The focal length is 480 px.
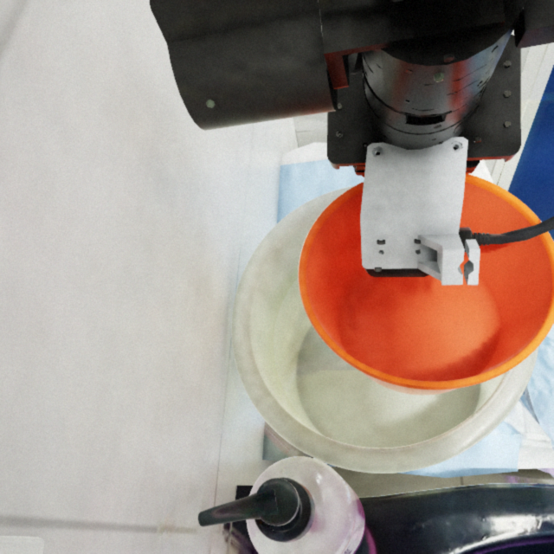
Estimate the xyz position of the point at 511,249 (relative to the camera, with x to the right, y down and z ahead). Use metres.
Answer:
(0.153, -0.018, 0.315)

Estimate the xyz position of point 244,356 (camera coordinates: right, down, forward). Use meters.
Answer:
(-0.026, 0.064, 0.388)

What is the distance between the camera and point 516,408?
1.681ft

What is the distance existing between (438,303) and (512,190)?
83.7cm

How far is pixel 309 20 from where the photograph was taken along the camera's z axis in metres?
0.169

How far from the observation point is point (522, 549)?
0.392 m

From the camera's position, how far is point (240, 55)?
6.99 inches

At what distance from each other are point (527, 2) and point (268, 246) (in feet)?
0.966

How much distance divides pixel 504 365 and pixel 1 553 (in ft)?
0.748

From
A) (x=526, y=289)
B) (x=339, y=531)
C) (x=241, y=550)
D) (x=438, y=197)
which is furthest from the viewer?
(x=241, y=550)

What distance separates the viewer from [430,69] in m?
0.166

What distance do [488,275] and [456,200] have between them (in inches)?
4.69

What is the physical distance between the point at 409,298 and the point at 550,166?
2.674ft

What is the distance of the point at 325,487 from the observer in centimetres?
28.1

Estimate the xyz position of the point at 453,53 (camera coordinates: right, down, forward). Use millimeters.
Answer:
(59, -75, 161)

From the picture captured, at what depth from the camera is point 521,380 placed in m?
0.345

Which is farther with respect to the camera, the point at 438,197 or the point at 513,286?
the point at 513,286

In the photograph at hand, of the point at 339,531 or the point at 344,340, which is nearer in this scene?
the point at 339,531

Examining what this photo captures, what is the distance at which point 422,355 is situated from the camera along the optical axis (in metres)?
0.347

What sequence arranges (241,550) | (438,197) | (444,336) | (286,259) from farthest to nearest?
(286,259) → (241,550) → (444,336) → (438,197)

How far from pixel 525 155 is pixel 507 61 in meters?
0.821

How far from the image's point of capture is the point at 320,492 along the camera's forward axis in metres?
0.275
